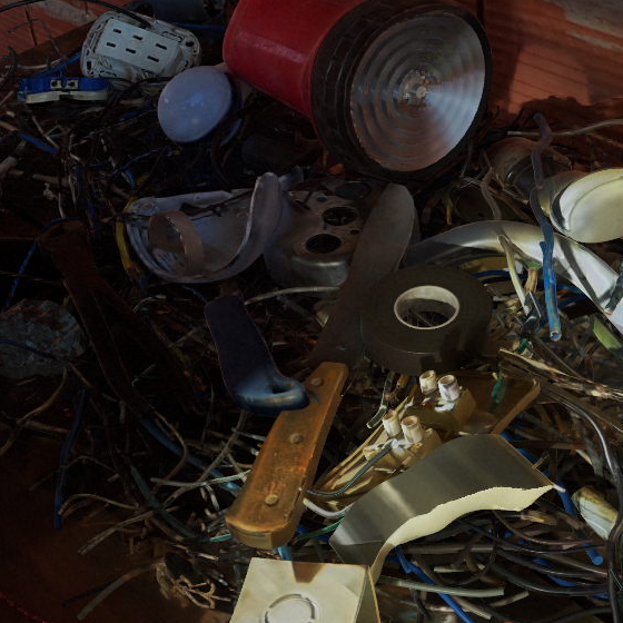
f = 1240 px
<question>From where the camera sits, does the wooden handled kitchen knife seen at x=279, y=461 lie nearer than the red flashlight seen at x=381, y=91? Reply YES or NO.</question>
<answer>YES</answer>
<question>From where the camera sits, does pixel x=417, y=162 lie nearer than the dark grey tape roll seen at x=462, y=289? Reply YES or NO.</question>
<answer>NO</answer>
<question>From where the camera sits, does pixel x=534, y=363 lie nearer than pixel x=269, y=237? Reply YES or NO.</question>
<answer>YES</answer>
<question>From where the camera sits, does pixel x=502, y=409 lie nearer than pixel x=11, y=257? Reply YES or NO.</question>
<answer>YES</answer>
